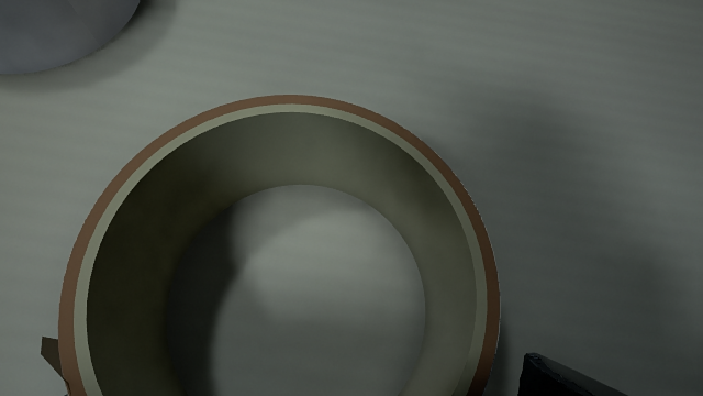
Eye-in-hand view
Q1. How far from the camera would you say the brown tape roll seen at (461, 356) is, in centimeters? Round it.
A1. 8

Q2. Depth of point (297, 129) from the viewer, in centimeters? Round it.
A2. 10

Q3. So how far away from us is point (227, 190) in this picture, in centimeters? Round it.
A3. 12

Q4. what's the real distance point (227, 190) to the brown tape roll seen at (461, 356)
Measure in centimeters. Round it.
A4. 8

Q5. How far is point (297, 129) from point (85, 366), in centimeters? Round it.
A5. 7

